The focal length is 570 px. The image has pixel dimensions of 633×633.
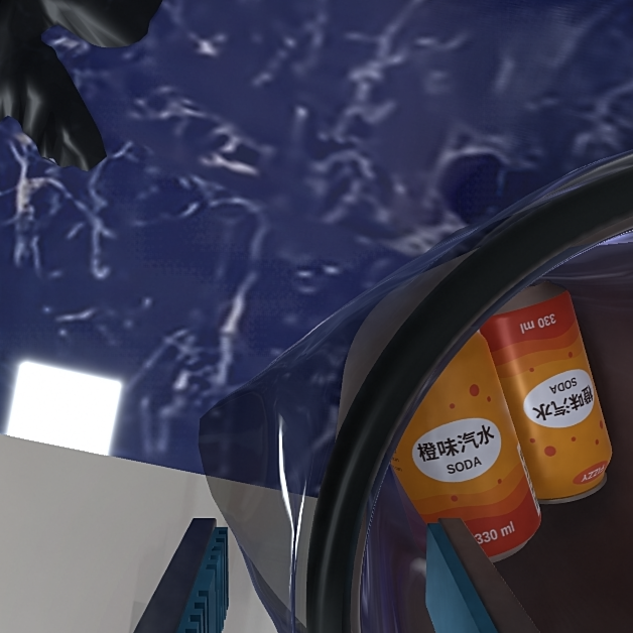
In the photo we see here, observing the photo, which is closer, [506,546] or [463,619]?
[463,619]

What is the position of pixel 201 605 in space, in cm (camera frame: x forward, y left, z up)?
(10.8, 2.2, -5.5)

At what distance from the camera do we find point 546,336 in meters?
0.293

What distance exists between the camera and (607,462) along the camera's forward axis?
1.005 ft

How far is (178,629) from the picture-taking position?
0.327ft

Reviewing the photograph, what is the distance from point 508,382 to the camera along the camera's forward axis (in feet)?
0.984

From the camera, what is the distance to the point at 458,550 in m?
0.126

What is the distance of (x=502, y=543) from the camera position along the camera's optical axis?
26.7cm

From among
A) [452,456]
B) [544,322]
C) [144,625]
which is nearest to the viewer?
[144,625]

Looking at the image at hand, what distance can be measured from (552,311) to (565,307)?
0.035 feet

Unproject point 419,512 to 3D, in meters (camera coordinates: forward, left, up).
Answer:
(0.280, -0.050, -0.095)

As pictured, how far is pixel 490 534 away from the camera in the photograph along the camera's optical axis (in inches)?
10.47

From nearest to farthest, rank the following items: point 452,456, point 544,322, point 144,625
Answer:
1. point 144,625
2. point 452,456
3. point 544,322

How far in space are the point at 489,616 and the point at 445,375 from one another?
0.164 metres

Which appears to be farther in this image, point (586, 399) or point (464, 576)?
point (586, 399)

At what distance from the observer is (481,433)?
0.871 ft

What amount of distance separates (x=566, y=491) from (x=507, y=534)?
0.193ft

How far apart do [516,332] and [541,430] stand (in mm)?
54

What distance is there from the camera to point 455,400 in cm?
26.3

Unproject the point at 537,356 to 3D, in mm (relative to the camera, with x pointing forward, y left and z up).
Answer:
(293, -113, -20)

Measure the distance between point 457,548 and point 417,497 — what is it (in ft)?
0.511

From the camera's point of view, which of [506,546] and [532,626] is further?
[506,546]
